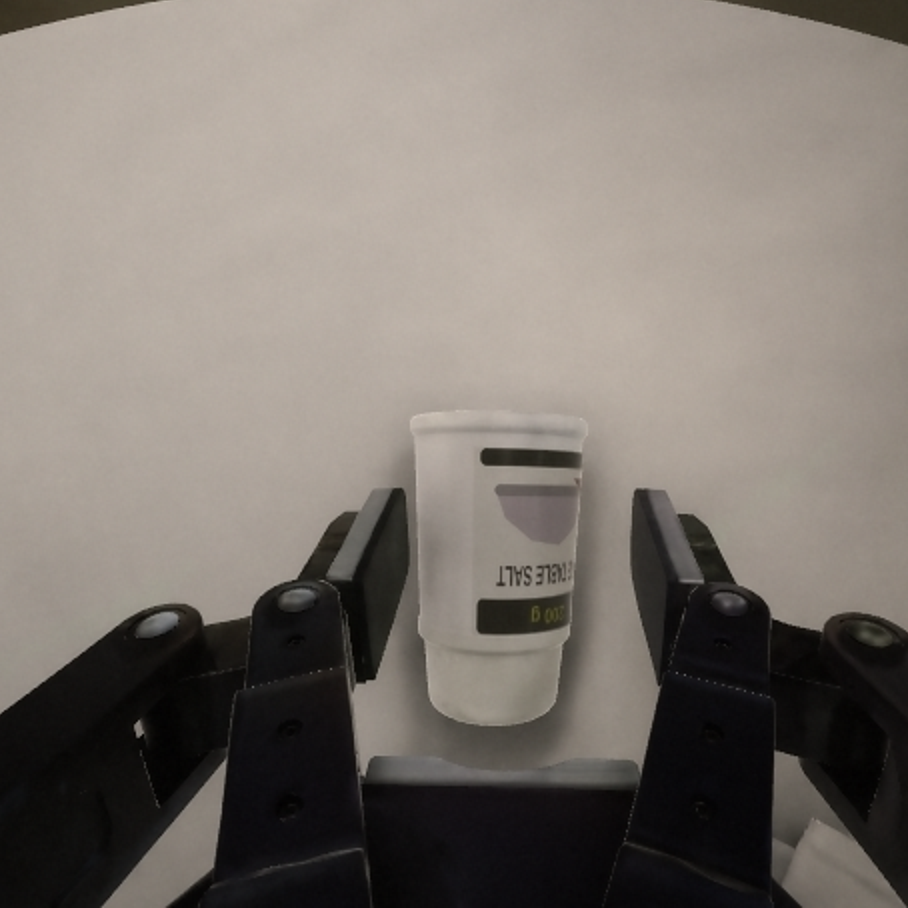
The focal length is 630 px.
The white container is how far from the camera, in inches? Around 5.3 inches.
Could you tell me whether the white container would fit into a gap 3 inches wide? Yep.
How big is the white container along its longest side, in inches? Around 2.7 inches.
